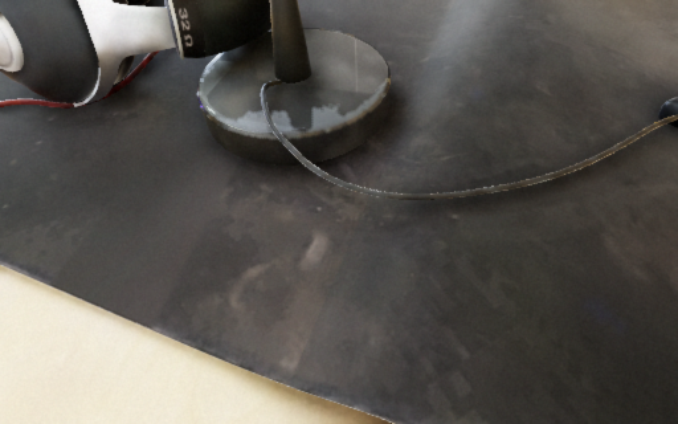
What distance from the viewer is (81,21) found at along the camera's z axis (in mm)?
206

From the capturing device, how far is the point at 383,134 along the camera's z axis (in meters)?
0.225

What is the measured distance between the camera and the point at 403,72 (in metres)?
0.266

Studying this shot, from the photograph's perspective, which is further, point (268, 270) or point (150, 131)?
point (150, 131)

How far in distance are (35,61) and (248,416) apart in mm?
226

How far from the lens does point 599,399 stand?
12.5 centimetres

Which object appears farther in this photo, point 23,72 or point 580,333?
point 23,72

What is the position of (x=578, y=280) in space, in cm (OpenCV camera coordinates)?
(9.5, 2.7, 15.0)

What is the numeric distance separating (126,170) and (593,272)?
0.785 feet

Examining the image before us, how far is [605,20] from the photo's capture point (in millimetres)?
262

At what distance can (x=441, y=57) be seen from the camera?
0.265m

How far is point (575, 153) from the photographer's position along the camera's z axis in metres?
0.190

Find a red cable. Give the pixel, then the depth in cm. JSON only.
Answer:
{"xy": [21, 102], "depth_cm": 25.6}

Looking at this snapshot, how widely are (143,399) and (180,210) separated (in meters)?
0.091

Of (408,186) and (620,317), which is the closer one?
(620,317)

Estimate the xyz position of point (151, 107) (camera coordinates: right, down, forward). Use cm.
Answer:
(-12.5, -6.9, 25.2)

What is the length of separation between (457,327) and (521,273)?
0.037 meters

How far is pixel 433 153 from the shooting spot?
19.8cm
